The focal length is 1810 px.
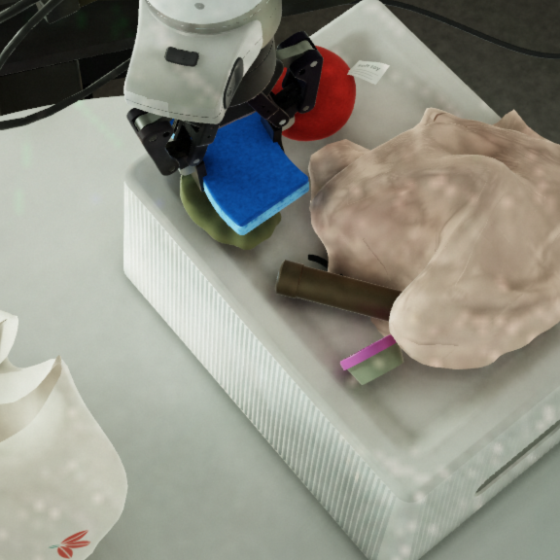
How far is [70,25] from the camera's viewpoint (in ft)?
5.363

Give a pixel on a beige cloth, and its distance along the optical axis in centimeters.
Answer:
[517,247], 126.6 centimeters

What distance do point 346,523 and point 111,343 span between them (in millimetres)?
251

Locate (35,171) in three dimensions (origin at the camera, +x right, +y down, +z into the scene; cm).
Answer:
(-21.1, -9.4, 156.0)

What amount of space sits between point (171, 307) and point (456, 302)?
0.995ft

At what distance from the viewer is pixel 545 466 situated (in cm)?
144.0

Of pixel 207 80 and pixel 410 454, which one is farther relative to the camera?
pixel 410 454

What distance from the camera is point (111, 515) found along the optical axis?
1.284m

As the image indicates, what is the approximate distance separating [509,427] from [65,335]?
1.313ft

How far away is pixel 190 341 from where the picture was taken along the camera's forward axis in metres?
1.470

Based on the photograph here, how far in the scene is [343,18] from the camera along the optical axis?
4.707 feet

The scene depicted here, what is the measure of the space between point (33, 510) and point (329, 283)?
0.269 metres

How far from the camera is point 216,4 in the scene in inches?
43.47

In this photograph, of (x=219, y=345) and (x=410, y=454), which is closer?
(x=410, y=454)

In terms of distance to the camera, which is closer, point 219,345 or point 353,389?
point 353,389

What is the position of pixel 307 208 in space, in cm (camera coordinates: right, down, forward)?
(2.1, -5.4, 136.7)

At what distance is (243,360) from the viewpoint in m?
1.372

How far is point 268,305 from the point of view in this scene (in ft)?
4.326
